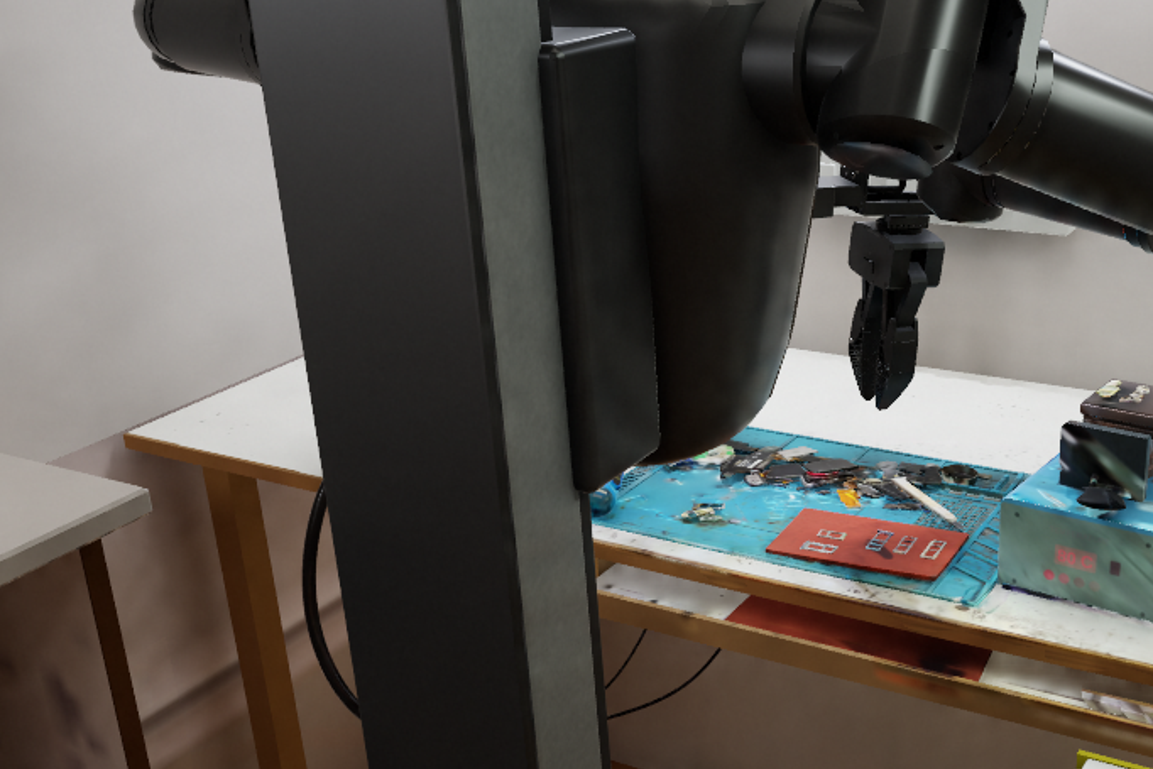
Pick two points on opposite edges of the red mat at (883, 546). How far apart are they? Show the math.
Real size ≈ 17.6 cm
Endpoints: (782, 530), (953, 557)
Size in pixels = √((953 − 782)² + (557 − 530)²) = 173 px
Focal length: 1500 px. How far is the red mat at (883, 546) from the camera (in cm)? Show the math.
Depth = focal length × real size / size in pixels = 1500 × 17.6 / 173 = 152.6 cm
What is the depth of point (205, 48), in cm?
119.2
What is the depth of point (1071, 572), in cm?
134.0
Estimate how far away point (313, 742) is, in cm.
224.3
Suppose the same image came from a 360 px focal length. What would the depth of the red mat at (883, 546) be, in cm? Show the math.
Depth = focal length × real size / size in pixels = 360 × 17.6 / 173 = 36.6 cm
